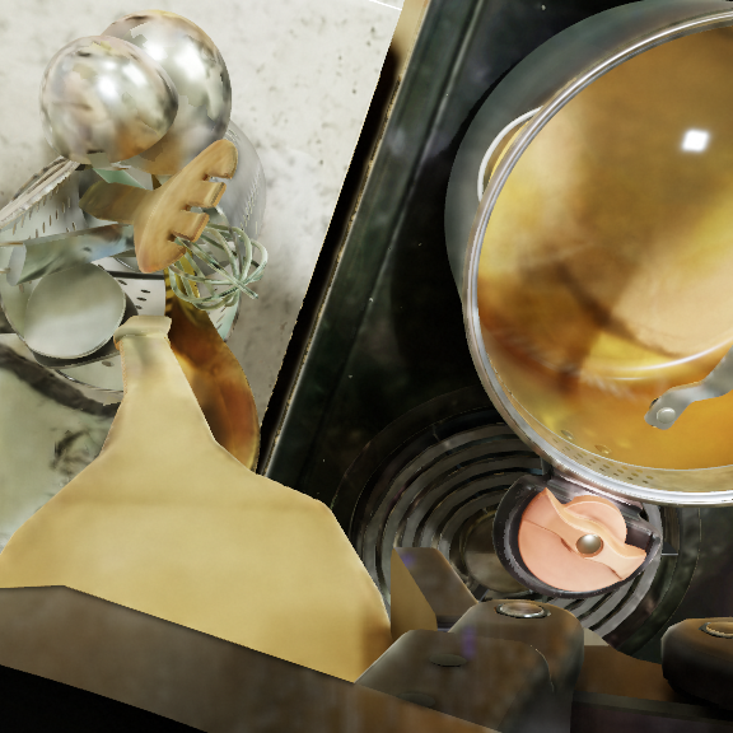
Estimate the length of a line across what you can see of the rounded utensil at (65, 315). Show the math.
Actual size ≈ 5.3 cm
Edges: (24, 329), (124, 297)
Apparent size = √((124 - 24)² + (329 - 297)²) = 105 px
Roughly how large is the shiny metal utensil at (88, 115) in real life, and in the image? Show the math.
Actual size ≈ 5.6 cm
Edges: (54, 150), (149, 54)
Apparent size = √((149 - 54)² + (150 - 54)²) = 135 px
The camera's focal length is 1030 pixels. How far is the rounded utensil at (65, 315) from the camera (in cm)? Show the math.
Depth = focal length × actual size / apparent size = 1030 × 5.3 / 105 = 52.0 cm
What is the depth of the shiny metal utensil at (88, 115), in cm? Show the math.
Depth = focal length × actual size / apparent size = 1030 × 5.6 / 135 = 42.7 cm
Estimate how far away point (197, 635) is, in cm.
2.1
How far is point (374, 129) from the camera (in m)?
0.737
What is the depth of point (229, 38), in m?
0.612
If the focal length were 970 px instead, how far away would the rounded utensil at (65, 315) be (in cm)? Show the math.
Depth = focal length × actual size / apparent size = 970 × 5.3 / 105 = 49.0 cm
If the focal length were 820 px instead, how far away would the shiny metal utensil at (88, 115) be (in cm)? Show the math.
Depth = focal length × actual size / apparent size = 820 × 5.6 / 135 = 34.0 cm
